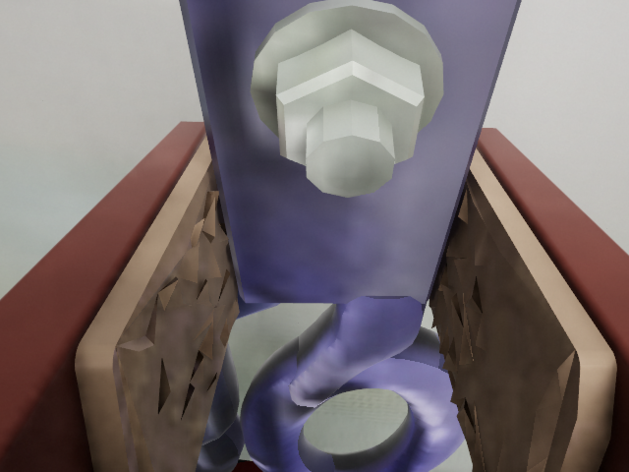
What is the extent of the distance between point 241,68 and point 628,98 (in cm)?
10.8

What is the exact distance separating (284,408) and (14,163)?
0.10 metres

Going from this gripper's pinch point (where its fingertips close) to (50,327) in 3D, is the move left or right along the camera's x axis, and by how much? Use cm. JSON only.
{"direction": "left", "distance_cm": 1.6}

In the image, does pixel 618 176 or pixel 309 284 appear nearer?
pixel 309 284

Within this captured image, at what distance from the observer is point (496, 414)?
44 mm

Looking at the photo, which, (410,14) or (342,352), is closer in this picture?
(410,14)

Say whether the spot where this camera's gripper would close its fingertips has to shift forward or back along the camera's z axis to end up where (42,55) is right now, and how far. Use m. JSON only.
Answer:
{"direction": "forward", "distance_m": 0.053}

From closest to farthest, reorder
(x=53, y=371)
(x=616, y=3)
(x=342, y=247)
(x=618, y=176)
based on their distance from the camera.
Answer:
(x=53, y=371) → (x=342, y=247) → (x=616, y=3) → (x=618, y=176)

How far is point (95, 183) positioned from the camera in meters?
0.15

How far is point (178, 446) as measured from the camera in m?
0.04

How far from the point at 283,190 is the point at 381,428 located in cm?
23.8

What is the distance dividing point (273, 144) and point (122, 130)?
99 millimetres

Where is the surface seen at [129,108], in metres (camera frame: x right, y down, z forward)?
(-0.041, -0.028, 0.132)

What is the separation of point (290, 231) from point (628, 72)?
94mm

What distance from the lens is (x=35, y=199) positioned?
0.16m

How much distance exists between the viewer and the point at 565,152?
0.442ft

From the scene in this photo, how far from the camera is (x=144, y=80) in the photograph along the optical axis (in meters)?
0.13

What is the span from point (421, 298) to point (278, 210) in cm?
2.3

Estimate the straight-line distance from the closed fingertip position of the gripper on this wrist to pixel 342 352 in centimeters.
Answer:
1.9

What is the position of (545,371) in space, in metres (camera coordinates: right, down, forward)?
(0.013, 0.008, 0.034)

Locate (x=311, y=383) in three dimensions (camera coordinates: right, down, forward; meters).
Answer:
(-0.001, 0.022, 0.088)

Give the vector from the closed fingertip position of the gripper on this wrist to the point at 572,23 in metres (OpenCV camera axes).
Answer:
(0.046, -0.039, 0.040)

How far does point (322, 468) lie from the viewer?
140 millimetres

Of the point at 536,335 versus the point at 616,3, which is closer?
the point at 536,335

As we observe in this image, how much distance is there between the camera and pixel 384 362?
8.5 centimetres

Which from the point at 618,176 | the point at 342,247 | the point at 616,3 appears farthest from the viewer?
the point at 618,176

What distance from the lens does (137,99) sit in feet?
0.43
